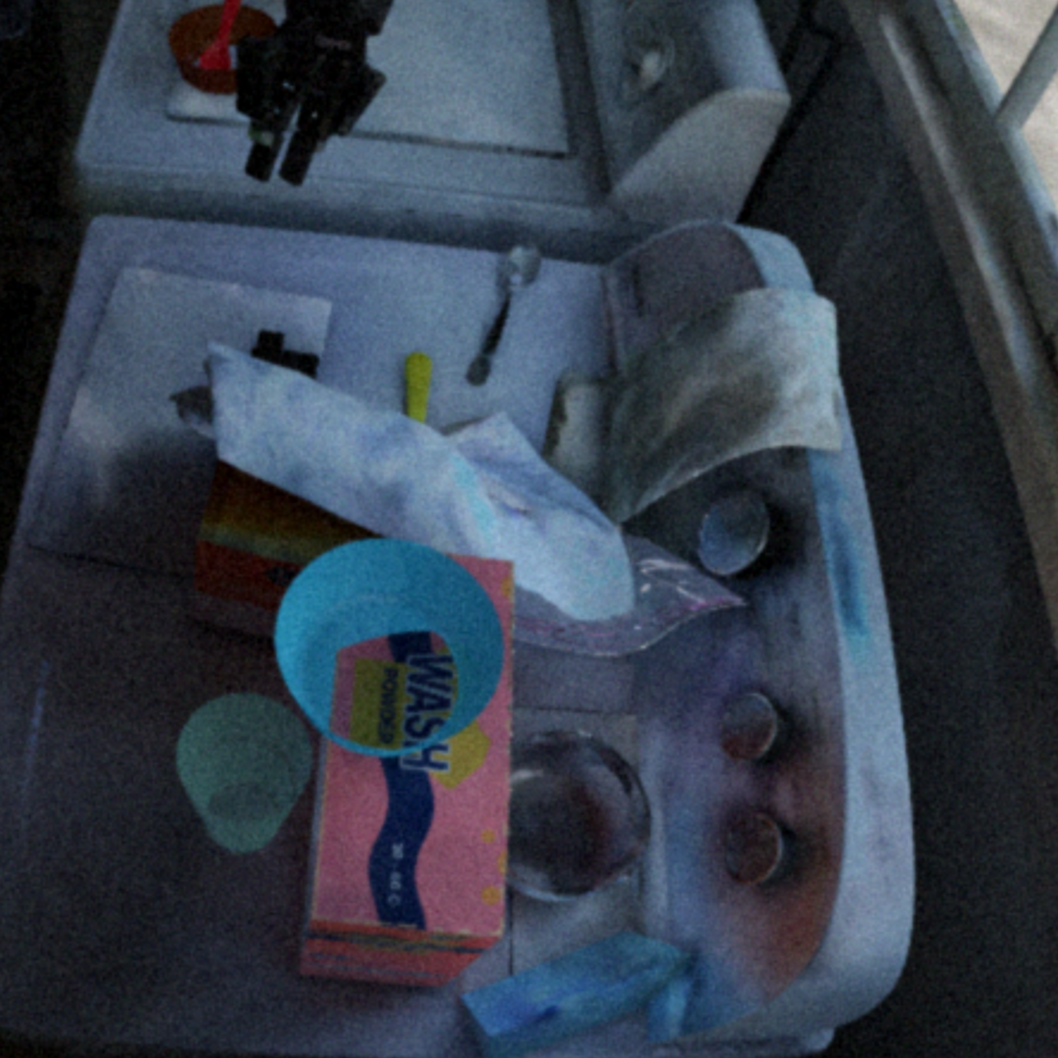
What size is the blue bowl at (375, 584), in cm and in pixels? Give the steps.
Actual size ~ 11.8 cm
Edge pixels: (291, 693), (488, 595)
Apparent size = sqrt((488 - 291)**2 + (693 - 595)**2) = 220 px
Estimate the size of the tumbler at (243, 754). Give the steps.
Actual size ~ 8.8 cm
Edge pixels: (215, 698), (278, 825)
Apparent size = sqrt((278 - 215)**2 + (825 - 698)**2) = 142 px
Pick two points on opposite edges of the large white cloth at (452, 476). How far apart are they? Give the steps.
Actual size ~ 34.3 cm
Edge pixels: (205, 371), (626, 551)
Apparent size = sqrt((626 - 205)**2 + (551 - 371)**2) = 458 px
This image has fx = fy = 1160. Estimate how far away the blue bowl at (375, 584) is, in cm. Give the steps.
Depth = focal length * actual size / apparent size = 1160 * 11.8 / 220 = 62.2 cm
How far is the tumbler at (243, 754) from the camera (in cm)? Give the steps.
Depth = focal length * actual size / apparent size = 1160 * 8.8 / 142 = 71.9 cm
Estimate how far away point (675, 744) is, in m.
0.826
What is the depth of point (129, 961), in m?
0.738
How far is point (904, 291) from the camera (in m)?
1.116
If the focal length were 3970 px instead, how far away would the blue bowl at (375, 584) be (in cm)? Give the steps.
Depth = focal length * actual size / apparent size = 3970 * 11.8 / 220 = 212.9 cm
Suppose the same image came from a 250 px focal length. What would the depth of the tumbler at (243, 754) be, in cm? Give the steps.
Depth = focal length * actual size / apparent size = 250 * 8.8 / 142 = 15.5 cm
